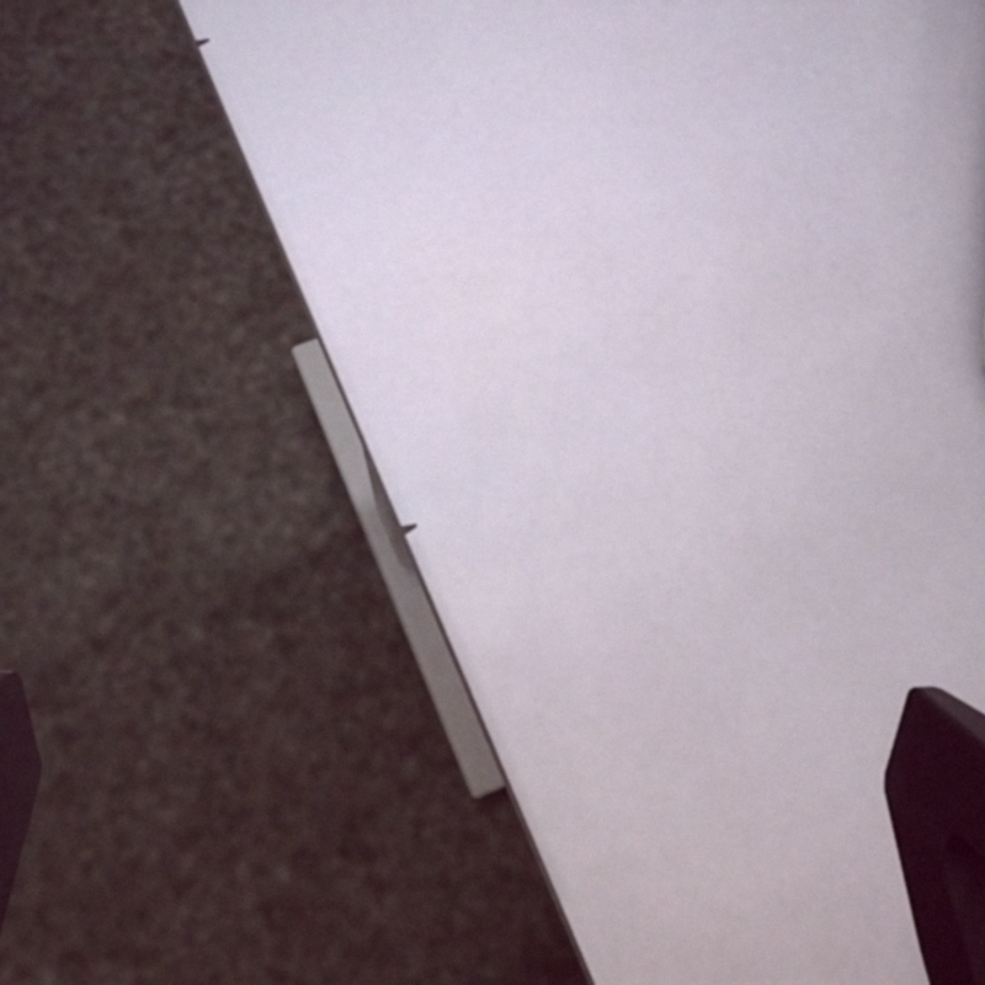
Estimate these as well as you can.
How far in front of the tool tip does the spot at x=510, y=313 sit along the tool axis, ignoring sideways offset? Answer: 139 mm
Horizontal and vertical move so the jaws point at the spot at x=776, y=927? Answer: 56 mm right, then 94 mm down
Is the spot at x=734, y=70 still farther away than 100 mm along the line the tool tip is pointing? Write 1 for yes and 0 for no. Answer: 1
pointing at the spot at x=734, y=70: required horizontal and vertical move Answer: 61 mm right, then 31 mm up
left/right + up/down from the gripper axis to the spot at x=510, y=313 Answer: 8 mm right, then 10 mm down
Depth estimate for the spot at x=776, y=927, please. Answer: 205 mm
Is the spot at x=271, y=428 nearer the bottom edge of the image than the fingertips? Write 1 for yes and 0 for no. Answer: 0
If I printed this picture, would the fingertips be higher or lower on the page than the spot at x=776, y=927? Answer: higher
